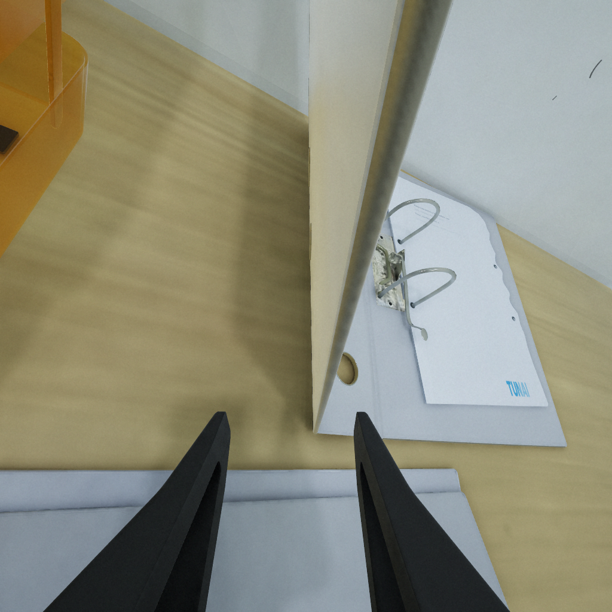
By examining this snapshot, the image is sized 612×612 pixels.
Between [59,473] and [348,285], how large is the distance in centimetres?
20.1

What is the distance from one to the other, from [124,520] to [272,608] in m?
0.09

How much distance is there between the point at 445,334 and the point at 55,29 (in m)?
0.38

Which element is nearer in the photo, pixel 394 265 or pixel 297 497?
pixel 297 497

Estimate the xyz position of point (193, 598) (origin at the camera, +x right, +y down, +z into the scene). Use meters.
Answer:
(-0.030, 0.079, 0.091)

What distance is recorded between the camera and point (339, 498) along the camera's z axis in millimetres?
233

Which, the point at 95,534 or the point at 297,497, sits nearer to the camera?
the point at 95,534

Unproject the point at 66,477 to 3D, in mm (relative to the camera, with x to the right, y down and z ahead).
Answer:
(-123, 88, 172)

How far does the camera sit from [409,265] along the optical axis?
1.246 ft

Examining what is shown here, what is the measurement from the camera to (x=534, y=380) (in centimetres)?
41.2

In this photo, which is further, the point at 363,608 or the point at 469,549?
the point at 469,549

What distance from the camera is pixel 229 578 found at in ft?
0.58

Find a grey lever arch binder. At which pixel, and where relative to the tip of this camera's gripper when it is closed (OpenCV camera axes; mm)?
(431, 341), offset (134, -4, 229)

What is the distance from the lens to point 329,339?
79 millimetres

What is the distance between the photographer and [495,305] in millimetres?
438

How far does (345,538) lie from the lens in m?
0.22

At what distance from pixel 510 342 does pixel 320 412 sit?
1.220ft

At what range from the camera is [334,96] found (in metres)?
0.06
